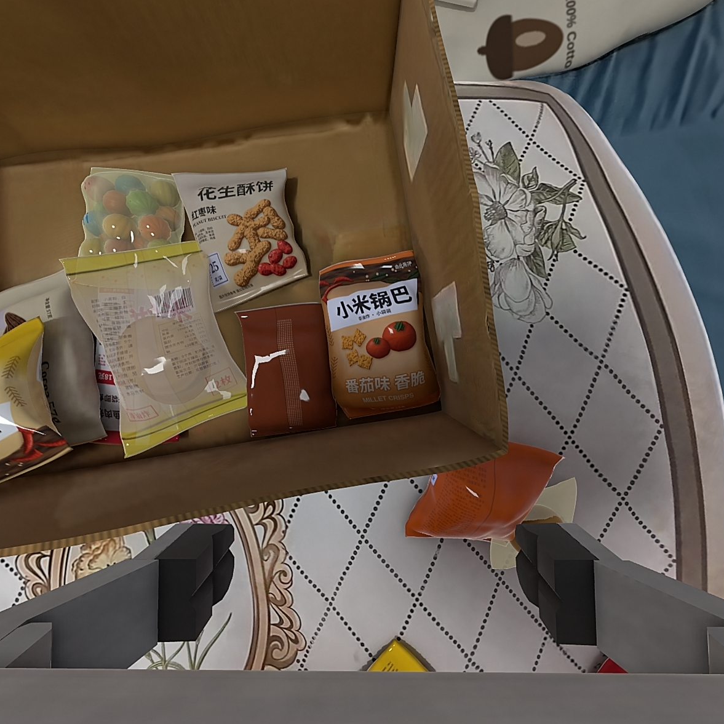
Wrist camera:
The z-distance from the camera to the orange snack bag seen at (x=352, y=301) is 19 centimetres.
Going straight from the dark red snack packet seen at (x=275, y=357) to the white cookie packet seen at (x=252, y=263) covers 7 centimetres.
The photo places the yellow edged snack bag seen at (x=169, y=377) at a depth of 18 centimetres.
